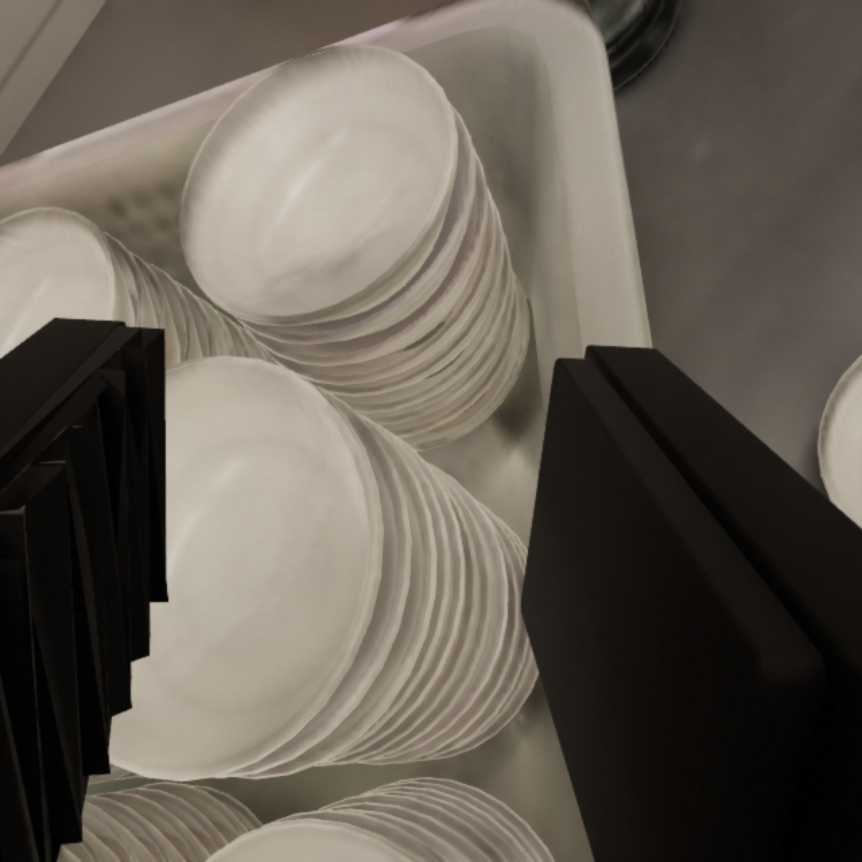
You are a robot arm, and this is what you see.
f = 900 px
(1) I'd like the distance from the camera to pixel (831, 275).
Solution: approximately 0.283 m
(2) Need the left-right offset of pixel (831, 275) wrt the fingertips.
Solution: right by 0.149 m
(3) How far laterally do the gripper fingers have to travel to be aligned with pixel (563, 245)?
Solution: right by 0.051 m
